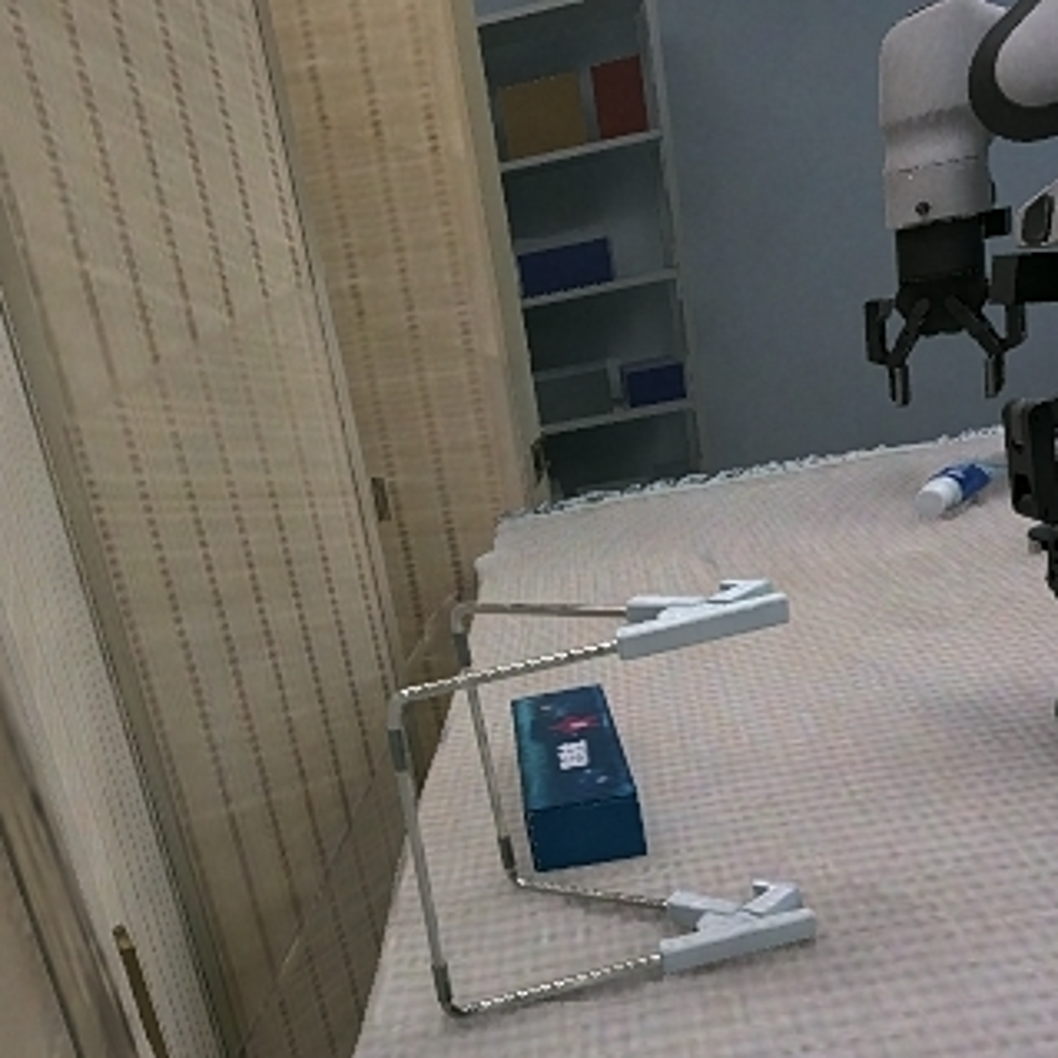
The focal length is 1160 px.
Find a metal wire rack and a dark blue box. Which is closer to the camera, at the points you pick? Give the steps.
Metal wire rack: pixel (681, 618), depth ~ 45.3 cm
Dark blue box: pixel (605, 827), depth ~ 59.7 cm
Depths: 45.3 < 59.7
Answer: metal wire rack
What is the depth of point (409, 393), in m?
1.557
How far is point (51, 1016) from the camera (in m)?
0.369
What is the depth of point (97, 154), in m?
0.824
